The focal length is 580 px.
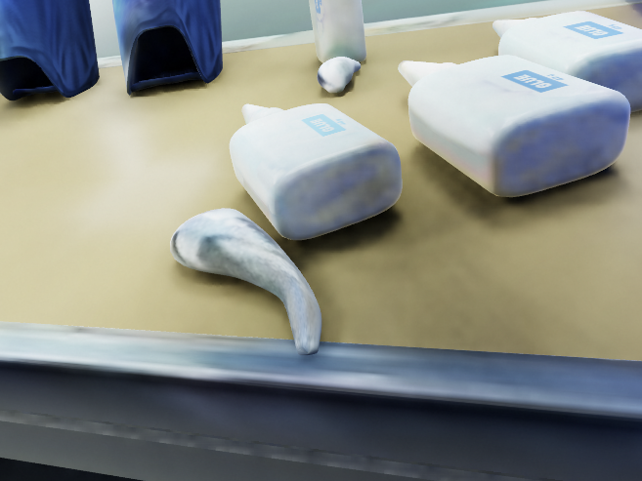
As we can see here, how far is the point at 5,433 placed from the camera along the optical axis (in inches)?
8.87

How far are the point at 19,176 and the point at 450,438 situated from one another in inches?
11.97

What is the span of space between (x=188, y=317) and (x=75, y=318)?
47 mm

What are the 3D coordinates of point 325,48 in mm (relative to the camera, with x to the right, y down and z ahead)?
(3, -140, 418)

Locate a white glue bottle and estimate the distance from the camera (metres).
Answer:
(536,115), 0.222 metres

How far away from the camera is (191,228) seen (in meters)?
0.223

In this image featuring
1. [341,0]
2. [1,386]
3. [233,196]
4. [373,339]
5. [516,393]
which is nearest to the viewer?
[516,393]

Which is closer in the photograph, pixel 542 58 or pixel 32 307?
pixel 32 307

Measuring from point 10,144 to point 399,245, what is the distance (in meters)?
0.318

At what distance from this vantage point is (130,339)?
7.81 inches

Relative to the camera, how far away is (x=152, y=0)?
40.4cm

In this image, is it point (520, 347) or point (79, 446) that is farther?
point (79, 446)

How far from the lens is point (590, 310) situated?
0.601 feet

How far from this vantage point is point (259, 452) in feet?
0.638

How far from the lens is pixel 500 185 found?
23.2 centimetres

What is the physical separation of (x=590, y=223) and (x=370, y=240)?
0.079 meters

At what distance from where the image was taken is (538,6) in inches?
18.62

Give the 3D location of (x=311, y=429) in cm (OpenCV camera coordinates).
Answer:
(-0.3, 5.8, 17.9)
